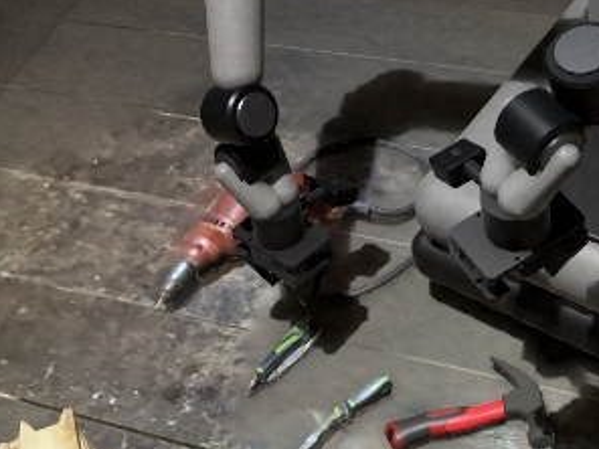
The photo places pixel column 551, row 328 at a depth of 45.3 inches.
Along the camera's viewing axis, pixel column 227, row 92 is 42.6 inches out.
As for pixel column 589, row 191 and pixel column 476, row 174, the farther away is pixel column 589, row 191.
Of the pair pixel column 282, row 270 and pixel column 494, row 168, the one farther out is pixel column 282, row 270.
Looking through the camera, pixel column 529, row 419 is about 45.3 inches away.
